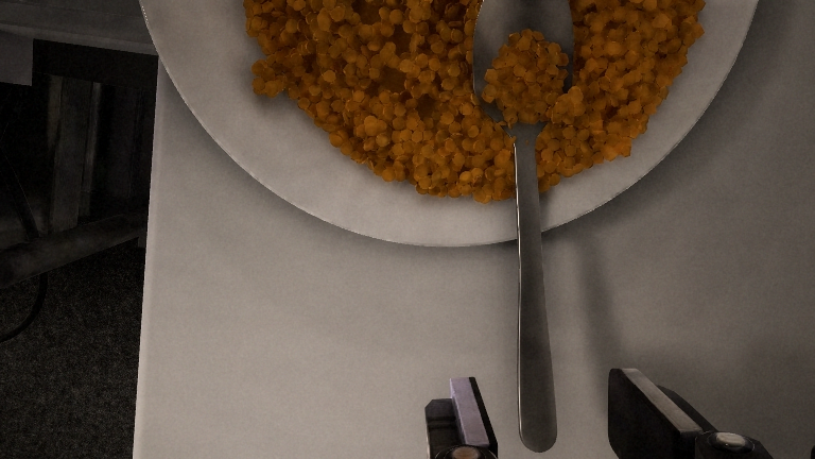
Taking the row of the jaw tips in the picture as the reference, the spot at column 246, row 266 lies above it.
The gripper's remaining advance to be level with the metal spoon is 32 mm.
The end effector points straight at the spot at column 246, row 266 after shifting 90 mm left and 25 mm up.
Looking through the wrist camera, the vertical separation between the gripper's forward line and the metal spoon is 22 mm up.
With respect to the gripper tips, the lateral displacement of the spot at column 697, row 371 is 72 mm right.
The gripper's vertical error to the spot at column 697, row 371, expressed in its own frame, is 15 mm down.
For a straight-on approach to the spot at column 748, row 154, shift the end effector 84 mm right and 64 mm up.
